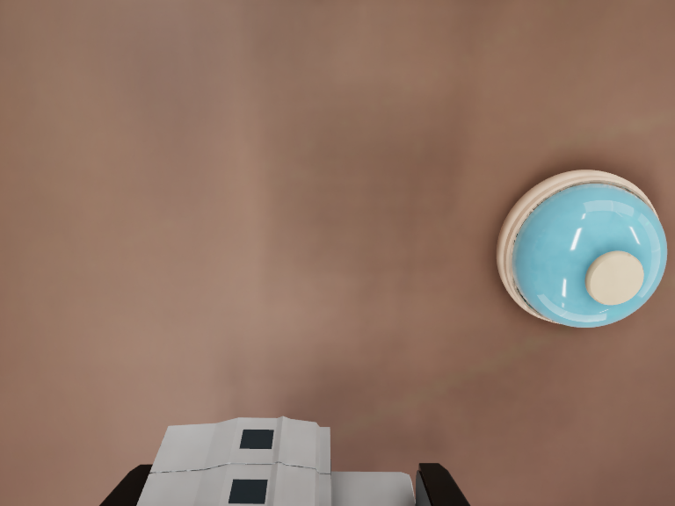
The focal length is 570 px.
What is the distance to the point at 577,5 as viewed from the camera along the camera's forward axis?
0.21 m

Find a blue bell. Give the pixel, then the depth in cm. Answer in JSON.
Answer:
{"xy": [581, 267], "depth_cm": 21.3}

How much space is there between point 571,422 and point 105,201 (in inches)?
9.31

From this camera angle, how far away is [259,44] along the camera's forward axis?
214 millimetres

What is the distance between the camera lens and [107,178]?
0.752 ft

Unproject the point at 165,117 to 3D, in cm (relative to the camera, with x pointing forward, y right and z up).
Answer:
(22.2, -6.7, 5.3)

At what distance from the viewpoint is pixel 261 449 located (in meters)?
0.14

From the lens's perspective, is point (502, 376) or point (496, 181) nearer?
point (496, 181)

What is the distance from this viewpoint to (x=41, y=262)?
0.24 meters

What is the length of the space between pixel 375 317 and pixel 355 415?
2.07 inches

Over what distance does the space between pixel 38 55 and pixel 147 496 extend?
0.551 ft

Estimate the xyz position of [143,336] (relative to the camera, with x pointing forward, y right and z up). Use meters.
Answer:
(0.254, -0.086, -0.037)

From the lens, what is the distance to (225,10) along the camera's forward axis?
210mm

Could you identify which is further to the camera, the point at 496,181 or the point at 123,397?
the point at 123,397

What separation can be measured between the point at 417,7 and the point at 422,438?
0.19m

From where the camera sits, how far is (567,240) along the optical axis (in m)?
0.21

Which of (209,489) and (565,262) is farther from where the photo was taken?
(565,262)

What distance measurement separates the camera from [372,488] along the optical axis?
0.15 metres
